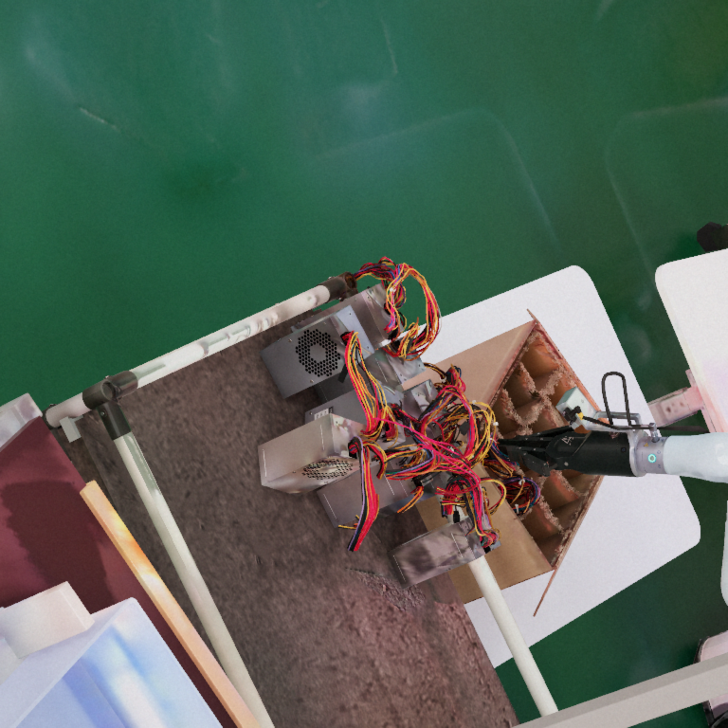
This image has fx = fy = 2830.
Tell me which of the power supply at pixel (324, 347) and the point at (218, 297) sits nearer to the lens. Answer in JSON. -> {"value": "power supply at pixel (324, 347)"}
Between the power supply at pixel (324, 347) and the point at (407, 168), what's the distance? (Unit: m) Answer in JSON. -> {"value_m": 1.99}
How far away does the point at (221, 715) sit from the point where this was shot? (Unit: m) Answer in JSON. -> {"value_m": 3.65}
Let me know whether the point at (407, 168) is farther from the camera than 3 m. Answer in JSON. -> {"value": true}
